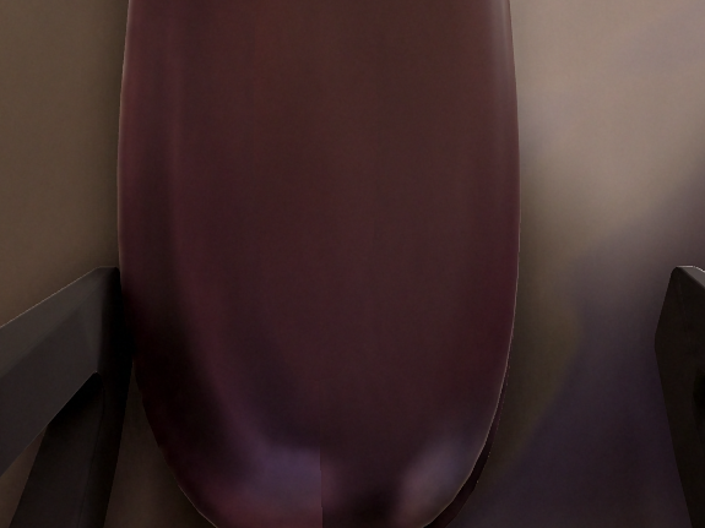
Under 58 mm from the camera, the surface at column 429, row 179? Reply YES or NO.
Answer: NO.
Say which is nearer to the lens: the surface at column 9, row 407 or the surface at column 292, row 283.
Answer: surface at column 9, row 407
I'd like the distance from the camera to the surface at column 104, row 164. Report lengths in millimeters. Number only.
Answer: 146
